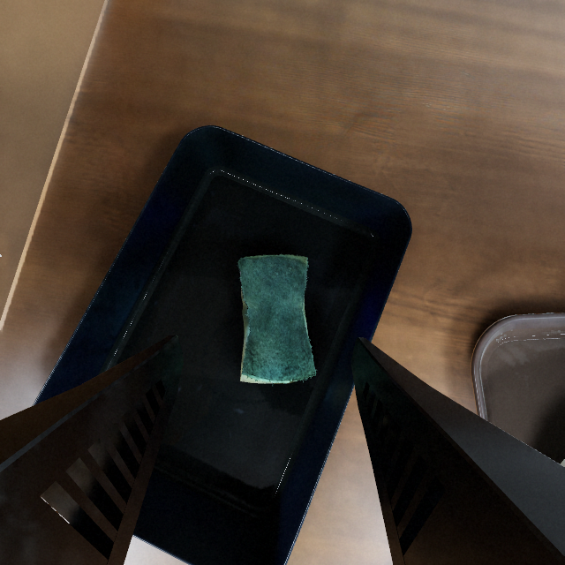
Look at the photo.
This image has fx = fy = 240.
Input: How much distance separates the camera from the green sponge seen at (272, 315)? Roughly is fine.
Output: 7 inches
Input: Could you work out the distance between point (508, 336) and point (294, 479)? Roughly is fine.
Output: 8 inches
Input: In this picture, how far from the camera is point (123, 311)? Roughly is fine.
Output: 7 inches
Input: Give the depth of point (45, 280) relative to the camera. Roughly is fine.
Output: 8 inches
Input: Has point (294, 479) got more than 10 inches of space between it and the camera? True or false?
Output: False
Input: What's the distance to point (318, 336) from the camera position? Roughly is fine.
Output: 8 inches
